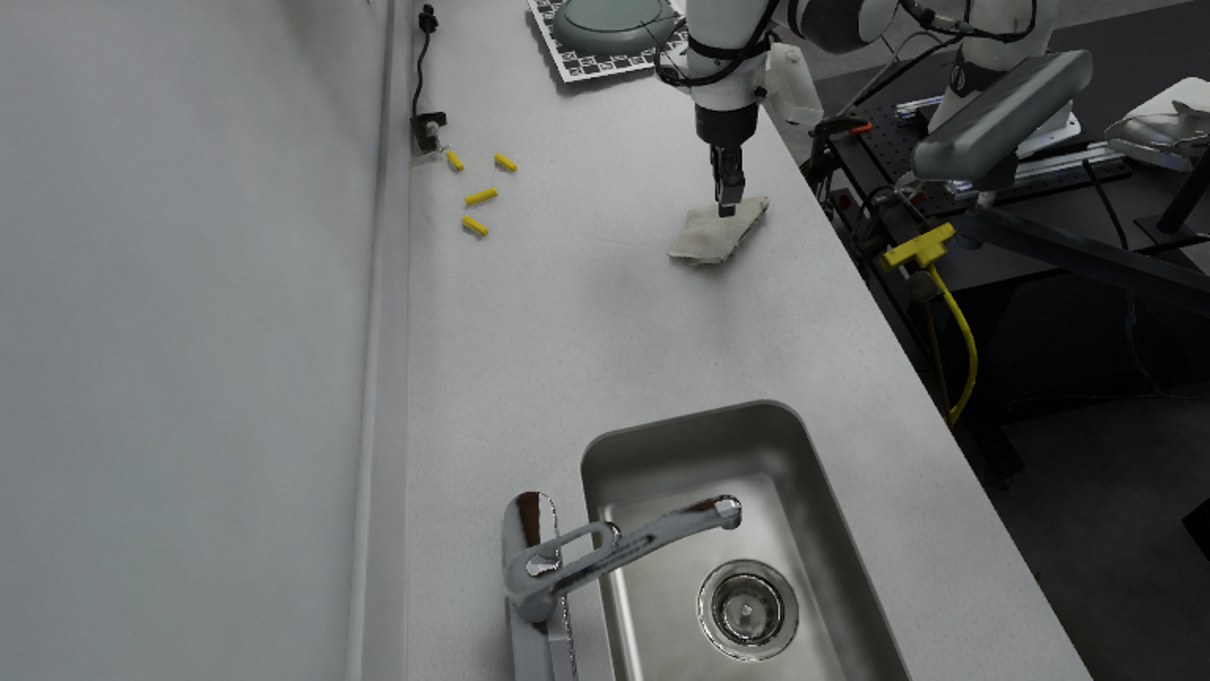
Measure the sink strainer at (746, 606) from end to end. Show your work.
Actual span ≈ 8.0 cm
Endpoints: (746, 575), (746, 644)
Apparent span = 644 − 575 = 69 px
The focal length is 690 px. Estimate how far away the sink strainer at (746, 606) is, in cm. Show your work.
Depth = focal length × actual span ÷ apparent span = 690 × 8.0 ÷ 69 = 80.0 cm
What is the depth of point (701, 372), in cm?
86.4
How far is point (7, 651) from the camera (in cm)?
28.9
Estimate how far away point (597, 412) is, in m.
0.846
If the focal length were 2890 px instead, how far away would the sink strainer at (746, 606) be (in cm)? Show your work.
Depth = focal length × actual span ÷ apparent span = 2890 × 8.0 ÷ 69 = 335.1 cm
